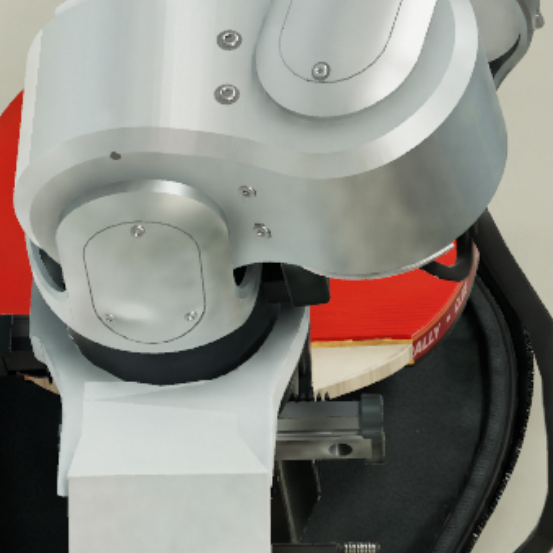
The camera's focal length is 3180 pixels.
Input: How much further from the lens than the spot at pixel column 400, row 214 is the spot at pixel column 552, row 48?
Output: by 0.378 meters
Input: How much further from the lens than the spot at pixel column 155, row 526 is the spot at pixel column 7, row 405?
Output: by 0.216 meters
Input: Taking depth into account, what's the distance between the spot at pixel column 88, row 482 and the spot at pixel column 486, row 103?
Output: Close to 0.129 meters.
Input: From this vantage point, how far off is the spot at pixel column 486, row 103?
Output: The depth is 0.669 meters.
